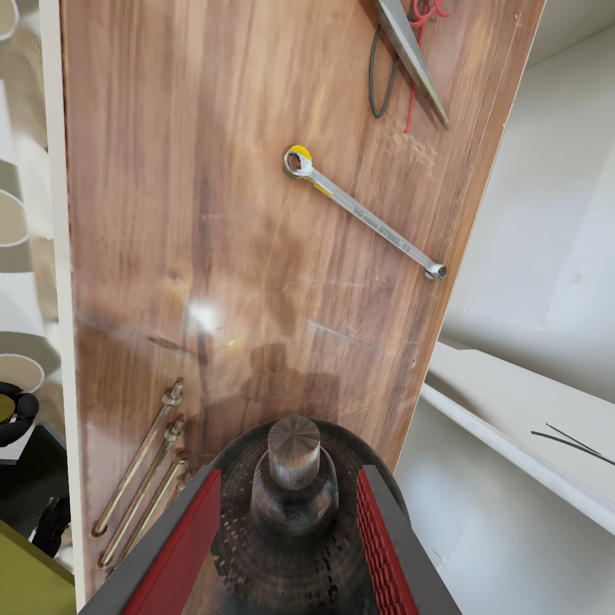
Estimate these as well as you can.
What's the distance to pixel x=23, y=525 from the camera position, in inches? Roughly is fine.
16
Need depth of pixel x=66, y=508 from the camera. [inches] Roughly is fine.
17
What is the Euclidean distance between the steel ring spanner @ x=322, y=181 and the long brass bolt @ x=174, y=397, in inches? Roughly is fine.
7
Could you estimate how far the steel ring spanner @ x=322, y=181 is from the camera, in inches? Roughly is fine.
6
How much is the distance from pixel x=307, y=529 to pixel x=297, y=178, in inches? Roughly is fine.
8
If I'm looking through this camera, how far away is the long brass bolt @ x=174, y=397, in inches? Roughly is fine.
6
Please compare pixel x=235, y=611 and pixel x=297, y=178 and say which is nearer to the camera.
pixel x=235, y=611
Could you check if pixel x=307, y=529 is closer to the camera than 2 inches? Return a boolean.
False
